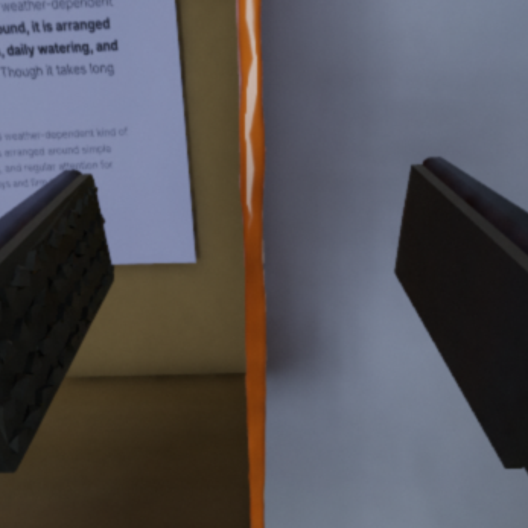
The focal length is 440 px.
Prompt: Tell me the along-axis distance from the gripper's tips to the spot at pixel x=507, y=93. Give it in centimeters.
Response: approximately 16.5 centimeters

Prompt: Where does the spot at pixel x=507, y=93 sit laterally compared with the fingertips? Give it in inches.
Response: right by 5.3 inches

